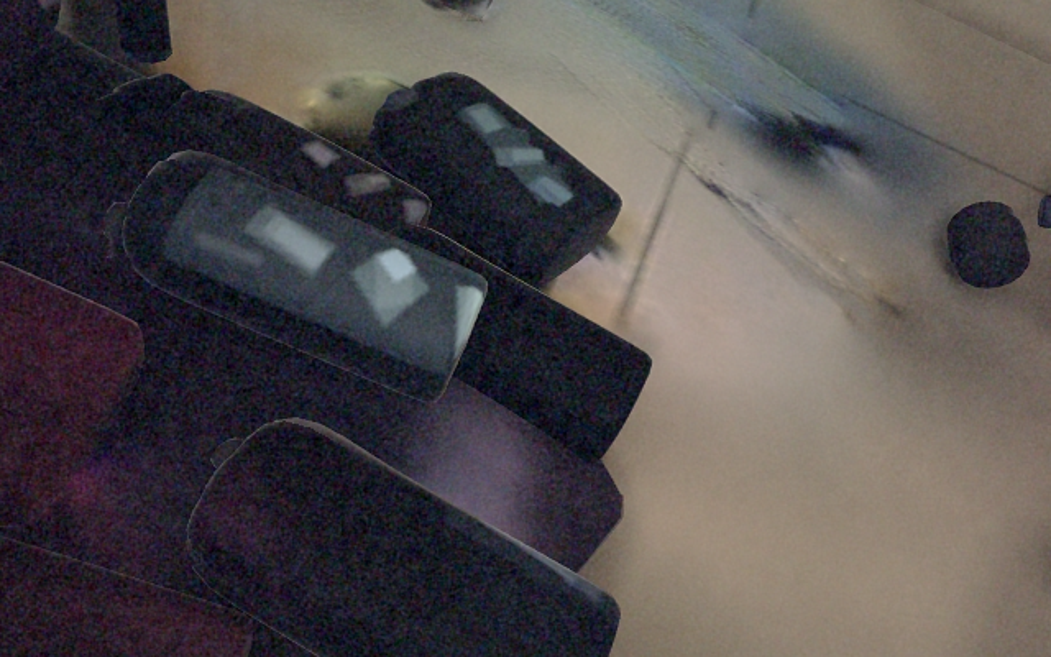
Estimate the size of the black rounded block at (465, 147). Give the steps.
True size ≈ 15.5 cm
Opposite edges: (396, 88), (588, 252)
Size in the image = √((588 − 396)² + (252 − 88)²) = 253 px
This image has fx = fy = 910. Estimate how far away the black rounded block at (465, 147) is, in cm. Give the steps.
Distance = focal length × true size ÷ size in the image = 910 × 15.5 ÷ 253 = 55.8 cm
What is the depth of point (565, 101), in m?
0.70
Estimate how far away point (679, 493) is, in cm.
50.2
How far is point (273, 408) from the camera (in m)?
0.41
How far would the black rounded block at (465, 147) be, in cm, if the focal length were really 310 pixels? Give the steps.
Distance = focal length × true size ÷ size in the image = 310 × 15.5 ÷ 253 = 19.0 cm
